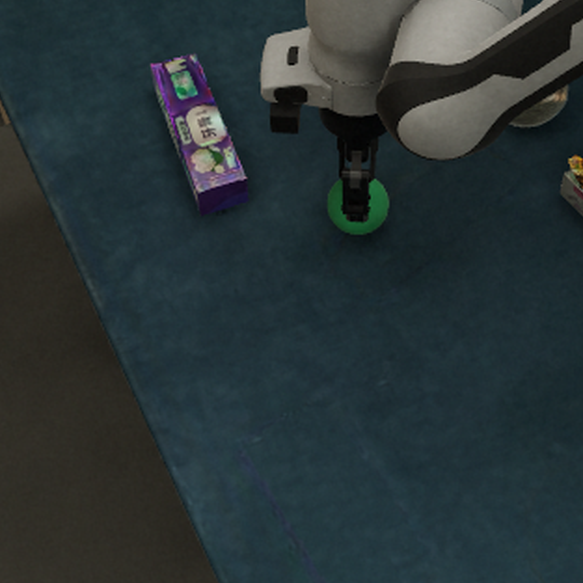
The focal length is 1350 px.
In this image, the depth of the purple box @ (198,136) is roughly 1.44 m.
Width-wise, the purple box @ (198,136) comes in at 0.06 m.
